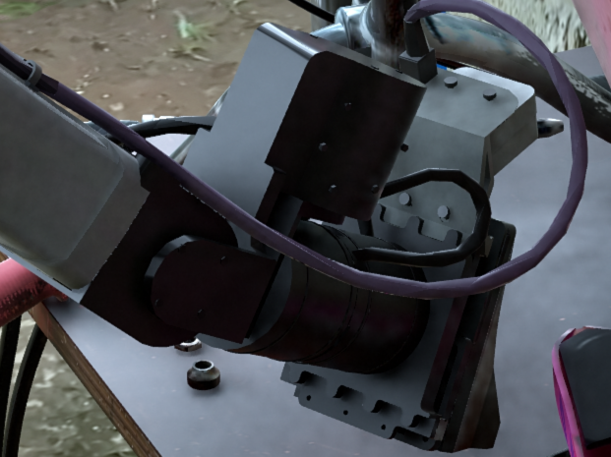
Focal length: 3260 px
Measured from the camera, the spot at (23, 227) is 4 ft away.
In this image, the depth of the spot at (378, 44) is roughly 5 ft.
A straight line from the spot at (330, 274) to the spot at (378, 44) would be 1 ft long.
